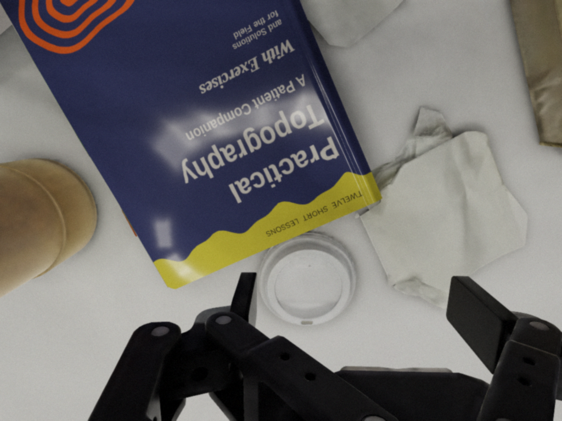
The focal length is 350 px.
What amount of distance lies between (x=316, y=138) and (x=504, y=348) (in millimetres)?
186

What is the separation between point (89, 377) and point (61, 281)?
0.11m

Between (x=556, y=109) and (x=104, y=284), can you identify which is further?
(x=104, y=284)

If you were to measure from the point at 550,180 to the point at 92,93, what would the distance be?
373mm

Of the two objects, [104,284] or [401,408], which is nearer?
[401,408]

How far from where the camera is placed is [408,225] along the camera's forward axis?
30.2cm

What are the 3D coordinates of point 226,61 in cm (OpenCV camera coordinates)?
(-3.8, -10.4, 24.2)

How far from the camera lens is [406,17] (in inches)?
10.69

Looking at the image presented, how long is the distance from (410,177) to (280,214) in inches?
4.53

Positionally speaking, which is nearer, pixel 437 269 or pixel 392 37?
pixel 392 37

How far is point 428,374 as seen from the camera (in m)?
0.09

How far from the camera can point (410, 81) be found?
28.3cm

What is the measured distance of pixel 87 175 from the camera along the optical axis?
0.31m

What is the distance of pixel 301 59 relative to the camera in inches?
9.44

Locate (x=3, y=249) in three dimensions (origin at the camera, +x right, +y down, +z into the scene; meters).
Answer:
(-0.170, 0.024, 0.213)

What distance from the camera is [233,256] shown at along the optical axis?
0.912 ft

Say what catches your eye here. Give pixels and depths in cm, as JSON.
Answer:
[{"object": "white cup lid", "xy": [320, 266], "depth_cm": 30.6}, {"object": "white crumpled napkin", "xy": [427, 253], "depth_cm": 30.6}]

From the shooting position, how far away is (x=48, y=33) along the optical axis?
0.24m
